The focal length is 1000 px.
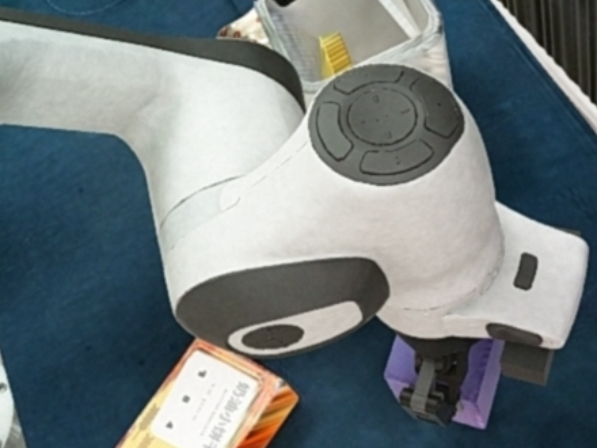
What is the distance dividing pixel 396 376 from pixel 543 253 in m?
0.204

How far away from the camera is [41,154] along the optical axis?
3.563 feet

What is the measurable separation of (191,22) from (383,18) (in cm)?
24.7

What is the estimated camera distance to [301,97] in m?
0.567

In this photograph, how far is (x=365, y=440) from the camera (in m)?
0.853

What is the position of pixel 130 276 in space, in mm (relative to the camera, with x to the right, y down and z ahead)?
(-167, 52, 986)

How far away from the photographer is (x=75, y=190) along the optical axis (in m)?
1.051

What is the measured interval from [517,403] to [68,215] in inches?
19.52

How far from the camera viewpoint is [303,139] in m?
0.465

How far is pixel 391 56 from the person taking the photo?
0.814 m

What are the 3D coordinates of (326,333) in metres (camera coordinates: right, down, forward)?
(0.014, 0.056, 0.515)

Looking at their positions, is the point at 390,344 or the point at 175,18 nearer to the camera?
the point at 390,344

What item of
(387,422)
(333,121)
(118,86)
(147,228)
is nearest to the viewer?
(333,121)

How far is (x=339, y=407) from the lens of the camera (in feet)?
2.860

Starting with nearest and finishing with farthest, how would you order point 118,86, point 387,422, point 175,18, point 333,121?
point 333,121 < point 118,86 < point 387,422 < point 175,18

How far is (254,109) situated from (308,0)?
42.4 cm

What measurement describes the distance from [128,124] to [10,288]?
532 millimetres

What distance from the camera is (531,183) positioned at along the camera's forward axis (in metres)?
0.920

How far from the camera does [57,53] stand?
18.76 inches

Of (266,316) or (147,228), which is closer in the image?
(266,316)

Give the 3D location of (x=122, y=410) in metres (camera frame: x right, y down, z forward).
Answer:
(-0.163, 0.174, 0.923)

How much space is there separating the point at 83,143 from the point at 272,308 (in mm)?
648
